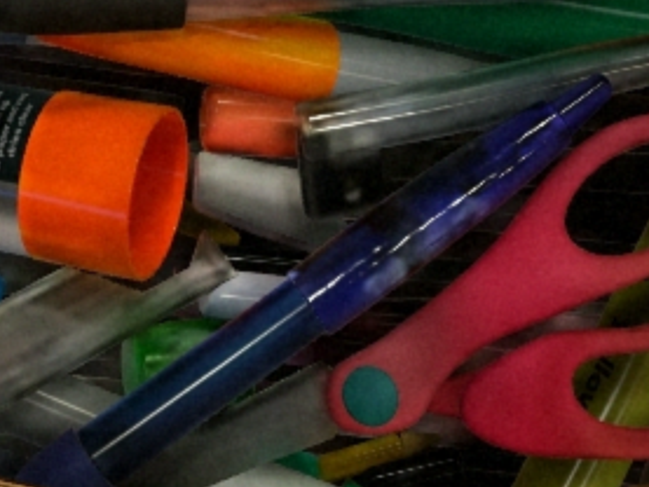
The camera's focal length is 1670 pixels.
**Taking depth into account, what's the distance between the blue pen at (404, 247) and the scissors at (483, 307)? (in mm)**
They're about 17 millimetres apart.

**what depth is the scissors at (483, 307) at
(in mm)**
258 millimetres.

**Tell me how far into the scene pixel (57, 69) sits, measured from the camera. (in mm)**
Pixel (57, 69) sits about 307 millimetres away.

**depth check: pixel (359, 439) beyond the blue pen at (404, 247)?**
yes

